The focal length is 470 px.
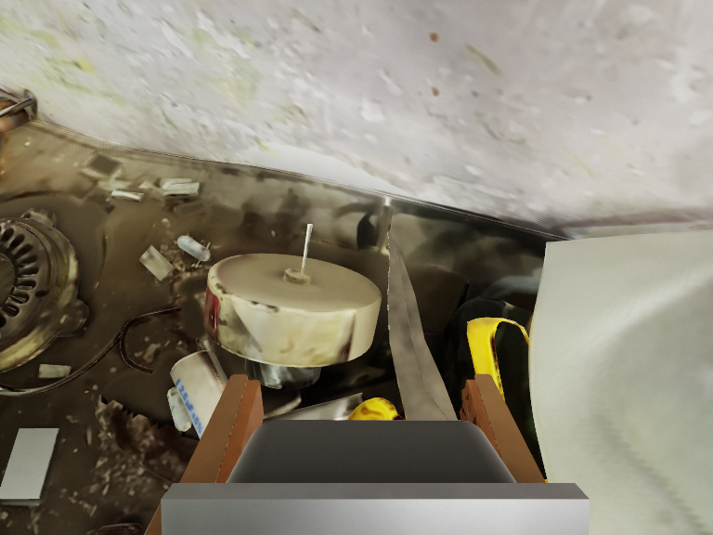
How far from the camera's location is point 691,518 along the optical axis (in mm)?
215

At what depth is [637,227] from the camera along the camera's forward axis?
267mm

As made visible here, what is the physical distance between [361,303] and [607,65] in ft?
0.52

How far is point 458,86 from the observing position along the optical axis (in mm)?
226

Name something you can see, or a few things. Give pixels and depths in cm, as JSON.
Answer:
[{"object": "slotted motor housing", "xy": [53, 268], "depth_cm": 33.1}, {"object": "cream-white cylinder", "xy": [282, 318], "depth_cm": 23.5}, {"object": "yellow handled scissors", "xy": [402, 316], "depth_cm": 26.9}]

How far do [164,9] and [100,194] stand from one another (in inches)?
7.08

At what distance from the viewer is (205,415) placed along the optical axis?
0.28 meters

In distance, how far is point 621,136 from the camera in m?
0.22

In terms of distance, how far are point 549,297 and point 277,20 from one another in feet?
0.62

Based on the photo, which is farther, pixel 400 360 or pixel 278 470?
pixel 400 360

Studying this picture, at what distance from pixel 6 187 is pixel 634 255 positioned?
1.462 feet

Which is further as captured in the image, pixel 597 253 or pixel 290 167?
pixel 290 167

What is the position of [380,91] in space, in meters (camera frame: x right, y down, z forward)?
(0.012, -0.091, 0.246)

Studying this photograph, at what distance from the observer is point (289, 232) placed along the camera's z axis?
0.35m

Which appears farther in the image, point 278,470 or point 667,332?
point 667,332

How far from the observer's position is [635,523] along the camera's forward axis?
0.22 m

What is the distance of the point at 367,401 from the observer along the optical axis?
0.833 feet

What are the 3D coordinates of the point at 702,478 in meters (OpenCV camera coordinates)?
(0.158, 0.097, 0.217)
